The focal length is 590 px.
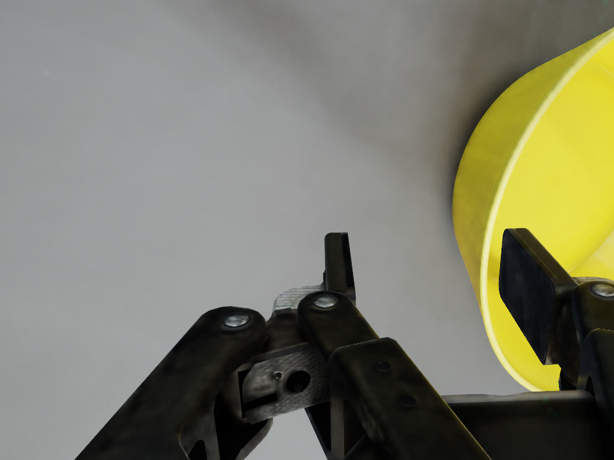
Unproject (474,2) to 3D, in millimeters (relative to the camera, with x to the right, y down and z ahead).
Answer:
(71, -96, 245)

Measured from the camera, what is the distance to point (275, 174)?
240mm

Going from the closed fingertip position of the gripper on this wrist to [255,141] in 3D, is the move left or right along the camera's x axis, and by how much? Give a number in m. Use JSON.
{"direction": "left", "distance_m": 0.055}

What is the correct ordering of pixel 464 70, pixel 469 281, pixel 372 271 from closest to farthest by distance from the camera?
1. pixel 464 70
2. pixel 372 271
3. pixel 469 281

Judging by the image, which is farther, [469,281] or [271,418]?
[469,281]

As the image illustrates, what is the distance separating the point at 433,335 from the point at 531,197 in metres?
0.087

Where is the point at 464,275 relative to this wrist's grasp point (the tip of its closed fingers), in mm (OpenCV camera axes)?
(46, 15, 128)

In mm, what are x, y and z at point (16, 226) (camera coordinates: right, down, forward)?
(-102, -1, 211)

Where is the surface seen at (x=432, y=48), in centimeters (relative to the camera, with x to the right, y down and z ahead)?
(5.3, -7.7, 24.5)

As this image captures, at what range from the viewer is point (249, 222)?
0.797ft

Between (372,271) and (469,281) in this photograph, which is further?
(469,281)

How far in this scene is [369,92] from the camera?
24.2cm

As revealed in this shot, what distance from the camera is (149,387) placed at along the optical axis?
10.0 centimetres

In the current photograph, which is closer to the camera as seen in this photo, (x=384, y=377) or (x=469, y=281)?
(x=384, y=377)

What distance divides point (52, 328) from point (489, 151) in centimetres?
18.2

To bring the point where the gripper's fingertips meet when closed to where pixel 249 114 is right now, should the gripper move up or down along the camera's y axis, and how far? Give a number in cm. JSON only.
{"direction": "up", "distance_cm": 5.3}

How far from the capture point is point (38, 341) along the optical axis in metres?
0.229

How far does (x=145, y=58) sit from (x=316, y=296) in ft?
0.409

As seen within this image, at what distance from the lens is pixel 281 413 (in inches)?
4.82

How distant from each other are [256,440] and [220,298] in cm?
13.3

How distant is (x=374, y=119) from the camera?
24.7 cm

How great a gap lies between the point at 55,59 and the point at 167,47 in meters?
0.037

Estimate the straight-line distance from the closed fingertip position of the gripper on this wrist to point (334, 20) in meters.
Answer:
0.108

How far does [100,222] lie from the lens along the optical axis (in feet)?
0.725

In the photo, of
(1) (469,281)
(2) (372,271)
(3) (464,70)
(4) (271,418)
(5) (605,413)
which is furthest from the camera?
(1) (469,281)

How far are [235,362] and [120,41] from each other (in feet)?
0.450

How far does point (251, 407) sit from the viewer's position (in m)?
0.120
